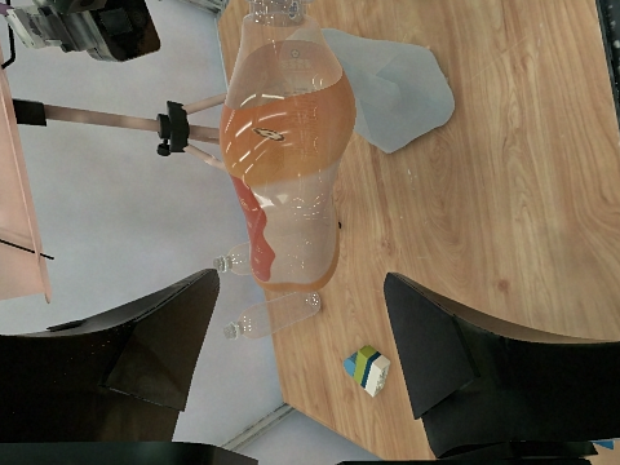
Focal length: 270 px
Operator: Taking depth into account, what's the distance between the clear bottle seen at (300,305) and pixel (469,78)?
Robot: Approximately 46.2 cm.
Operator: Find out if pixel (208,209) is farther than 200 cm from the camera
Robot: No.
Operator: Looking at this photo, what's the depth of pixel (469,78)?
Robot: Approximately 33.5 cm.
Operator: Looking at this photo, what's the depth of the clear bottle seen at (300,305)?
Robot: Approximately 55.6 cm.
Operator: So how far away from us is pixel (460,222) in this picture?
Robot: Approximately 36.4 cm.
Operator: How far does the camera sit from pixel (36,302)?
Robot: Approximately 51.6 cm.
